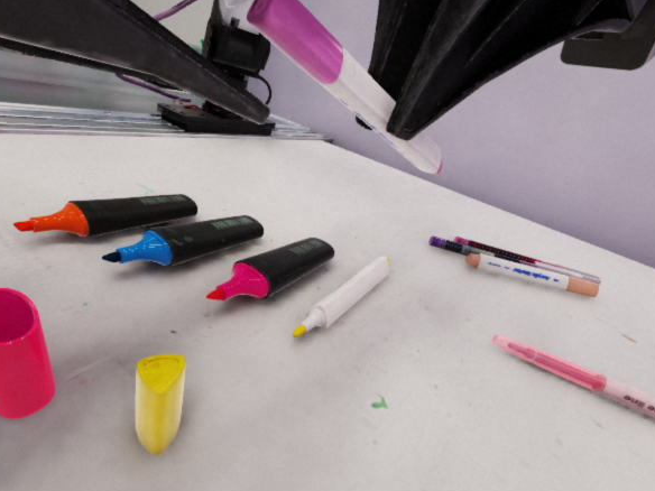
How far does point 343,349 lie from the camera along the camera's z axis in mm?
153

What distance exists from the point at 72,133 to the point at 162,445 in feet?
1.142

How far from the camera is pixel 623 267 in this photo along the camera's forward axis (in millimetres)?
446

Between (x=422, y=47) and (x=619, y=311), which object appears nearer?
(x=422, y=47)

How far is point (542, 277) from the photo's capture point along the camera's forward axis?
300 mm

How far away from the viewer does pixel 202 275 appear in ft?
0.546

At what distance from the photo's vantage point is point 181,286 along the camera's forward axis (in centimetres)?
15.3

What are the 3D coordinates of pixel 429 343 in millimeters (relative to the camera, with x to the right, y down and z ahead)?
(54, 55, 178)

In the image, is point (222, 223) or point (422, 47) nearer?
point (422, 47)

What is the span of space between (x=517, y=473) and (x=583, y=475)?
3.2 cm

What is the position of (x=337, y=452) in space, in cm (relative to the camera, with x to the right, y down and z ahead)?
(0.2, 7.2, 10.8)

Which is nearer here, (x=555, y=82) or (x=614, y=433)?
(x=614, y=433)

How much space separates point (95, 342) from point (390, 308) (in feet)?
0.506

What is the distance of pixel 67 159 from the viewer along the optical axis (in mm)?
241

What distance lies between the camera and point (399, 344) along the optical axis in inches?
6.67

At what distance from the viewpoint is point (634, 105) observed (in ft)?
1.613

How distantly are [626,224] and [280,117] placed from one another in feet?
2.316

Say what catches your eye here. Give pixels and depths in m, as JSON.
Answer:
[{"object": "pink highlighter cap", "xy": [1, 339], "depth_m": 0.070}, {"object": "purple pen cap", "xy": [302, 48], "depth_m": 0.090}, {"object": "black highlighter pen", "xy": [117, 215], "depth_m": 0.167}, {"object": "yellow pen cap", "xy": [151, 391], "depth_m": 0.075}]
